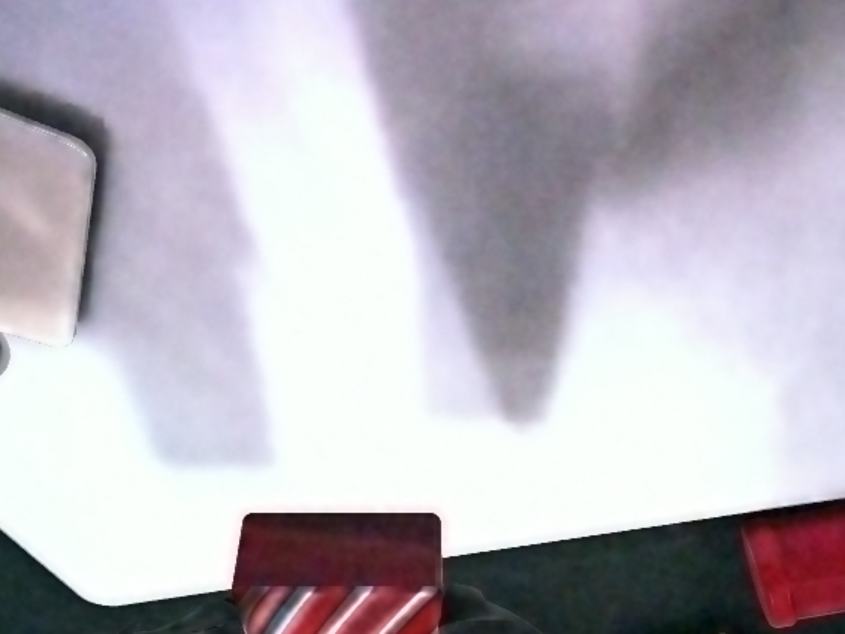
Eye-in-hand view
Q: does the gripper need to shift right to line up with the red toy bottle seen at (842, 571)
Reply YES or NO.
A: YES
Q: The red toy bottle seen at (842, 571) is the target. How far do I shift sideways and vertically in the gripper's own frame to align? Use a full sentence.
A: Aligning the claw with the red toy bottle seen at (842, 571) in the gripper frame takes 0.112 m right and 0.048 m down.
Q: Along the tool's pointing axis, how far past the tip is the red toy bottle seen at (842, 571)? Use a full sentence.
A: Depth-wise, along the approach, the red toy bottle seen at (842, 571) lies in front of the fingers by 0.075 m.
